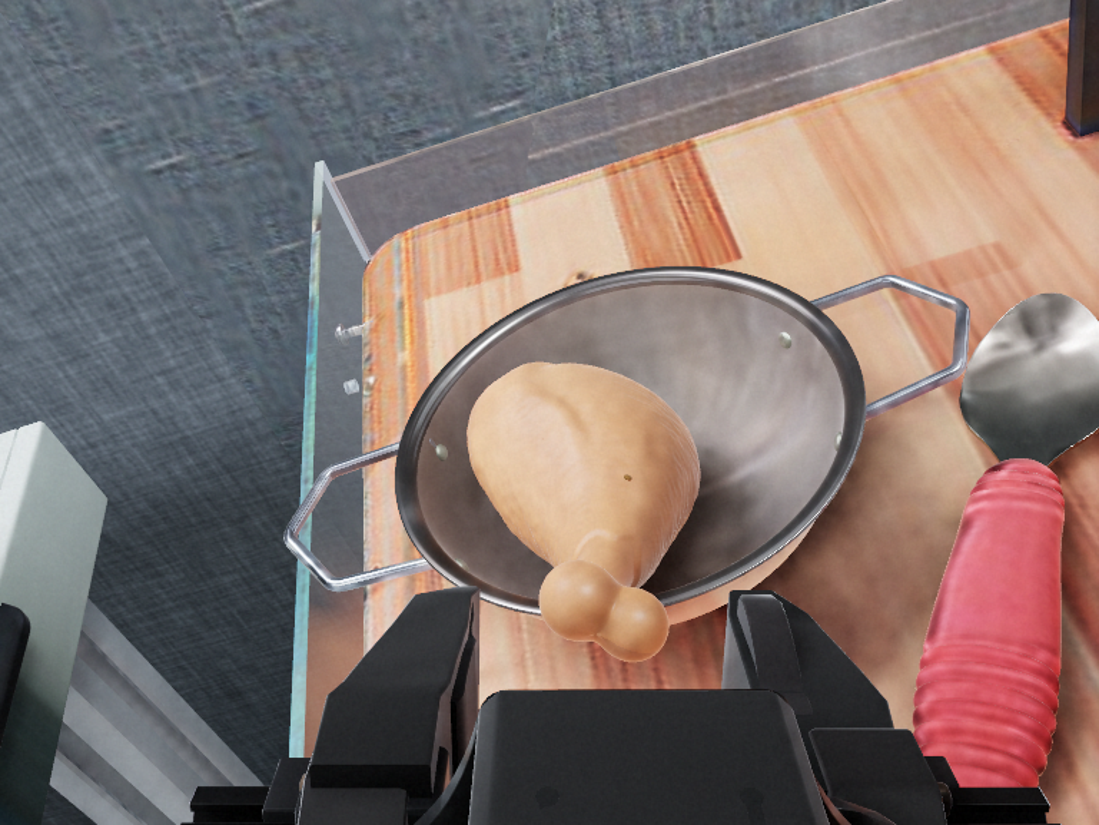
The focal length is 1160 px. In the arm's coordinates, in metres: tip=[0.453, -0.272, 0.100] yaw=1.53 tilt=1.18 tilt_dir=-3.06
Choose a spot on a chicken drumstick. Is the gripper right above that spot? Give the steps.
Chicken drumstick: pixel (601, 489)
Spot straight below the gripper: (674, 820)
Offset right in the image ≈ -0.001 m
Offset up in the image ≈ 0.045 m
Image right, in the arm's axes = (cos(yaw), sin(yaw)) = (cos(1.53), sin(1.53)) = (0.041, 0.999)
Image up, in the arm's axes = (-sin(yaw), cos(yaw)) = (-0.999, 0.041)
Move = offset right × image right + offset up × image up = -0.001 × (0.041, 0.999) + 0.045 × (-0.999, 0.041) = (-0.045, 0.001) m
Target = tip + move = (0.453, -0.272) + (-0.045, 0.001) = (0.408, -0.271) m
Distance to move = √((-0.045)² + 0.001²) = 0.045 m
Lined up (within 0.02 m)? 0.045 ≥ 0.02, so no
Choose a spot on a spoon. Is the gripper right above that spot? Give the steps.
Spoon: pixel (1009, 719)
Spot straight below the gripper: (674, 820)
Offset right in the image ≈ 0.060 m
Offset up in the image ≈ 0.002 m
Image right, in the arm's axes = (cos(yaw), sin(yaw)) = (cos(1.53), sin(1.53)) = (0.041, 0.999)
Image up, in the arm's axes = (-sin(yaw), cos(yaw)) = (-0.999, 0.041)
Move = offset right × image right + offset up × image up = 0.060 × (0.041, 0.999) + 0.002 × (-0.999, 0.041) = (0.000, 0.060) m
Target = tip + move = (0.453, -0.272) + (0.000, 0.060) = (0.453, -0.212) m
Distance to move = √(0.000² + 0.060²) = 0.060 m
Lined up (within 0.02 m)? 0.060 ≥ 0.02, so no
